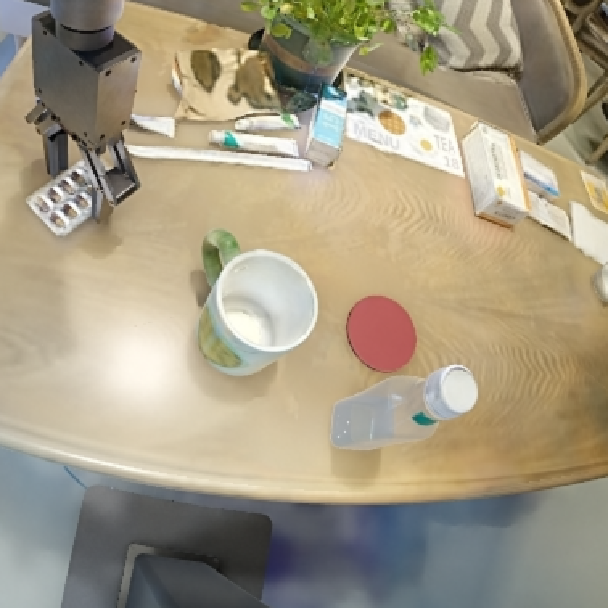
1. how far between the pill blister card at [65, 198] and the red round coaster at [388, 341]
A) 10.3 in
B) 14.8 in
B) 14.8 in
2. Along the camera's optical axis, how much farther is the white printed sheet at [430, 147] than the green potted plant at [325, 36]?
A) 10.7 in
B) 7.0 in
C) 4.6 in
B) 7.0 in
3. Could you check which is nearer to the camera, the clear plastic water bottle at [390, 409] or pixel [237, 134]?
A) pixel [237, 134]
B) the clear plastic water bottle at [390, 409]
B) the clear plastic water bottle at [390, 409]
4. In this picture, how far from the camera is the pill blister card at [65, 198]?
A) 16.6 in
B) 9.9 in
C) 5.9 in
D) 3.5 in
A) 16.6 in
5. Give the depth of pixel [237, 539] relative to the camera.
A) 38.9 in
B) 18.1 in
A) 38.9 in
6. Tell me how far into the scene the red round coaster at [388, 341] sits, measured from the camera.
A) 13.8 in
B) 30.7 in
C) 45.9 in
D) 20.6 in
D) 20.6 in
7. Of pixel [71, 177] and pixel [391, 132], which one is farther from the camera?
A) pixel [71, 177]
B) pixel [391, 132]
B) pixel [391, 132]
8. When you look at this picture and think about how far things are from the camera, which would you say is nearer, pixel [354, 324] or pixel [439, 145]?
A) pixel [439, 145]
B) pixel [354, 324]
B) pixel [354, 324]
